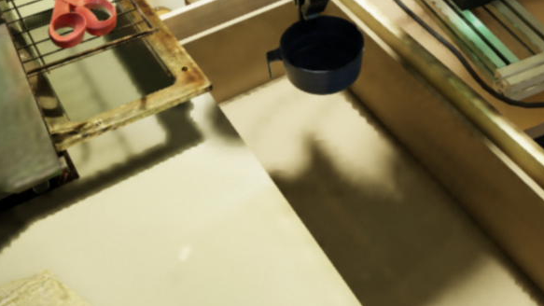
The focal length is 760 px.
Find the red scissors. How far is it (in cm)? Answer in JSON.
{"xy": [65, 1], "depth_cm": 89.3}
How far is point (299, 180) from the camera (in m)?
1.15
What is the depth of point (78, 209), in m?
0.85
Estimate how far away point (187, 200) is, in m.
0.85
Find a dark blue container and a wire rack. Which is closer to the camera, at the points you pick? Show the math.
Dark blue container: at (334, 48), depth ≈ 101.9 cm
Wire rack: at (115, 42), depth ≈ 82.2 cm
Depths: 82.2 < 101.9
Answer: wire rack
